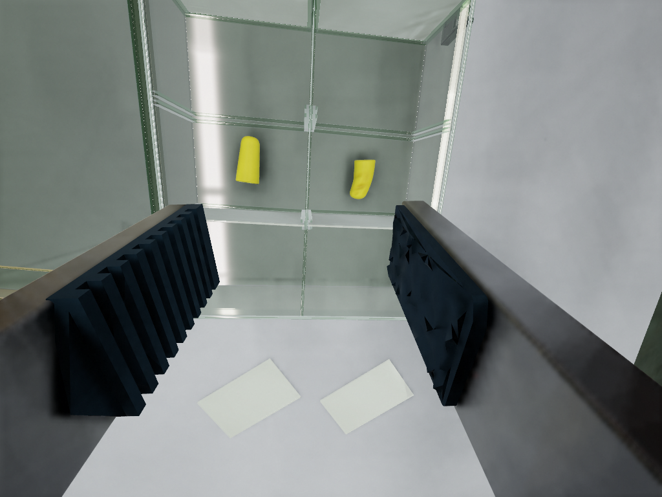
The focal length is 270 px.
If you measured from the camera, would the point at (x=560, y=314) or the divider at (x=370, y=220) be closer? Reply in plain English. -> Depth-wise, of the point at (x=560, y=314) and the divider at (x=370, y=220), the nearer is the point at (x=560, y=314).
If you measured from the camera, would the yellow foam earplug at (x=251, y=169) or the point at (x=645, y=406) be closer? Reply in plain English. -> Depth-wise, of the yellow foam earplug at (x=251, y=169) and the point at (x=645, y=406), the nearer is the point at (x=645, y=406).
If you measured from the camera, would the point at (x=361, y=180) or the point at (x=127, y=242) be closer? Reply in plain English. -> Depth-wise, of the point at (x=361, y=180) and the point at (x=127, y=242), the nearer is the point at (x=127, y=242).
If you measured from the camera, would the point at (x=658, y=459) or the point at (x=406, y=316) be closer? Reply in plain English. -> Depth-wise, of the point at (x=658, y=459) and the point at (x=406, y=316), the nearer is the point at (x=658, y=459).
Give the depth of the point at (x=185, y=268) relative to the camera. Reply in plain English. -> From the lens, the point at (x=185, y=268) is about 61 mm away.
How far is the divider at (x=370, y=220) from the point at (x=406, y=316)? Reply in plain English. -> The real-world distance between the divider at (x=370, y=220) and the point at (x=406, y=316) is approximately 92 mm.
